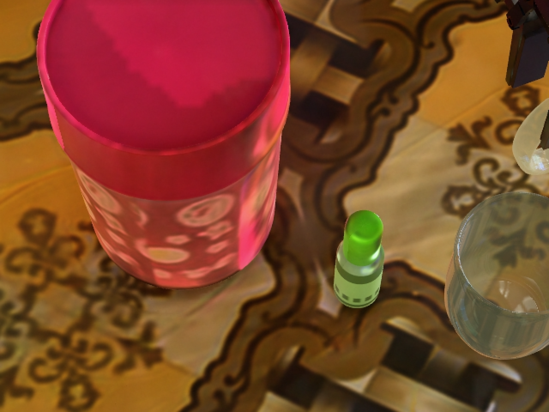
Prompt: I'm trying to figure out if the surface at (248,80) or the small green bottle at (363,293) is closer to the camera. Which?
[A] the surface at (248,80)
[B] the small green bottle at (363,293)
Response: [A] the surface at (248,80)

Prompt: distance from camera to the surface at (525,61)?
[A] 162.1 cm
[B] 83.8 cm
Response: [B] 83.8 cm

Prompt: what depth is the surface at (181,193) at
[A] 18.4 cm
[B] 77.7 cm
[C] 37.8 cm
Response: [B] 77.7 cm

Prompt: Distance between the surface at (181,193) and the small green bottle at (363,293) please
[A] 16.1 cm
[B] 11.3 cm
Response: [A] 16.1 cm

Prompt: I'd like the distance from the camera to the surface at (101,153).
[A] 75.1 cm
[B] 40.1 cm
[C] 140.5 cm
[D] 21.5 cm
Response: [A] 75.1 cm

Prompt: Looking at this photo, what's the depth of the surface at (178,247)?
[A] 84.9 cm
[B] 13.8 cm
[C] 25.3 cm
[D] 46.3 cm
Response: [A] 84.9 cm

Prompt: Estimate how far from the lens the surface at (156,141) is.
[A] 36.0 cm
[B] 17.3 cm
[C] 74.7 cm
Response: [C] 74.7 cm

